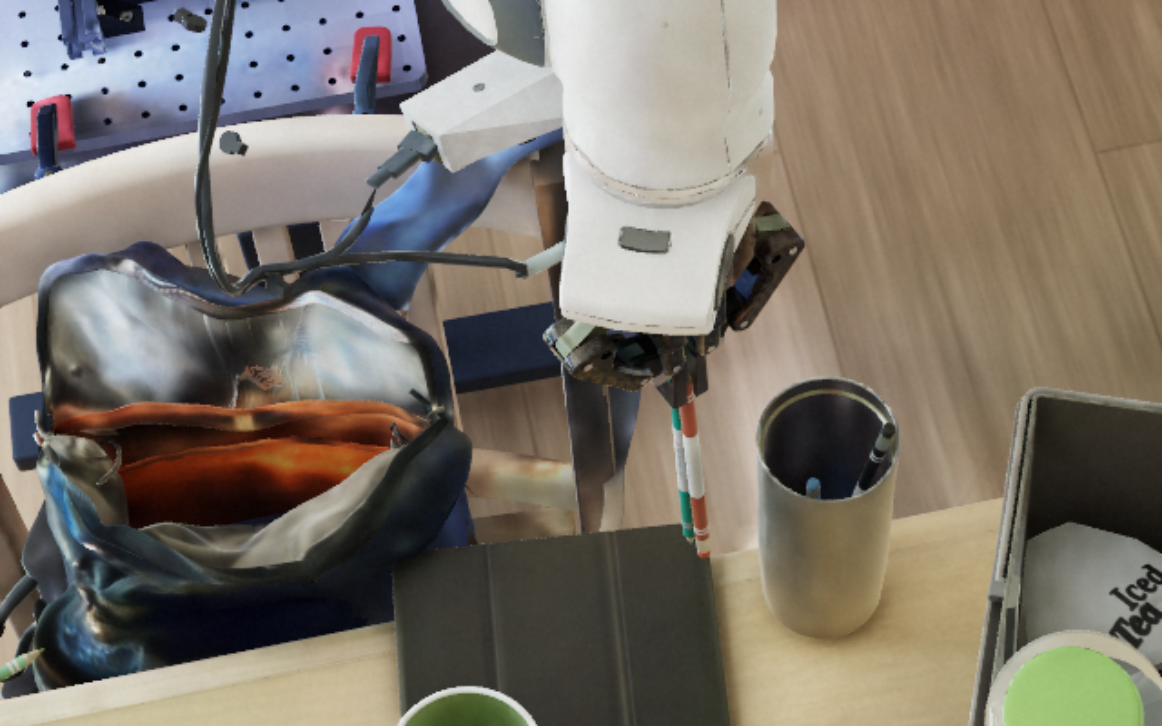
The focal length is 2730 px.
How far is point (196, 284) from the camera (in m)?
1.703
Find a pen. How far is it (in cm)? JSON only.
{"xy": [877, 451], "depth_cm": 150.3}
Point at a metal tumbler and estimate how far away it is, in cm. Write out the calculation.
Position in the image: (803, 550)
Edges: (758, 507), (892, 507)
Apparent size = 892 - 758 = 134 px
Actual size ≈ 7.5 cm
Depth = focal length × actual size / apparent size = 2730 × 7.5 / 134 = 152.8 cm
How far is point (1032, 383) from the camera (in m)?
2.600
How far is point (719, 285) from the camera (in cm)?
112.1
